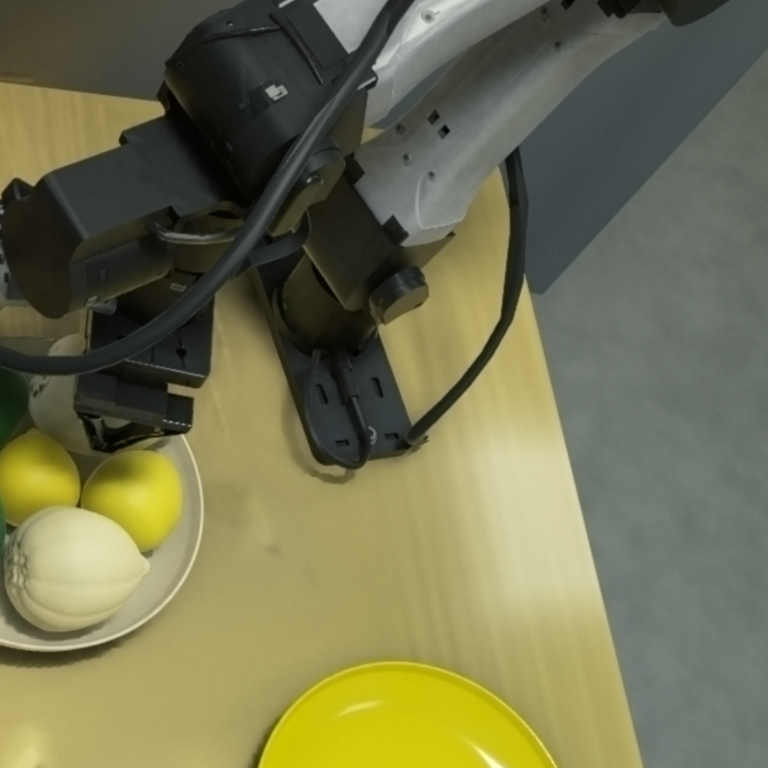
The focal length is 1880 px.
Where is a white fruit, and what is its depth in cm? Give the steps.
Location: (68, 587)
Edge pixels: (21, 615), (114, 522)
Size in the image = sqrt((114 - 21)**2 + (615 - 522)**2) = 132 px
Actual size ~ 7.0 cm
Distance = focal length * actual size / size in the image = 1880 * 7.0 / 132 = 99.7 cm
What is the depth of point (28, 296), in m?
0.87
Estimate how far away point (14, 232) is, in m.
0.85
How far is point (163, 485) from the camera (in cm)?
104.8
